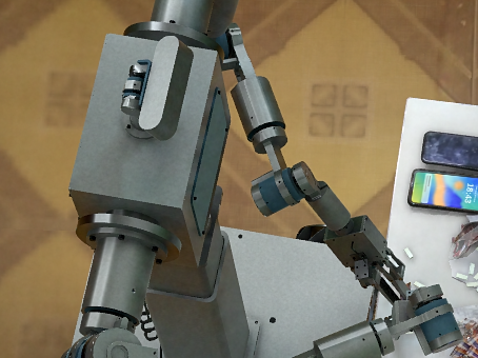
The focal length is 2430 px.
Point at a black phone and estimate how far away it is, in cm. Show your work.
Location: (438, 142)
Edge pixels: (456, 168), (461, 134)
Apparent span = sqrt((461 - 456)**2 + (168 - 134)**2) = 34 px
True span ~ 6.7 cm
Depth = focal length * true span / apparent span = 2430 * 6.7 / 34 = 478.9 cm
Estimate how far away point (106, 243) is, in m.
3.783
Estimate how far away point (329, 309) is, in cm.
496.9
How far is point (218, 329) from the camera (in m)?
4.536
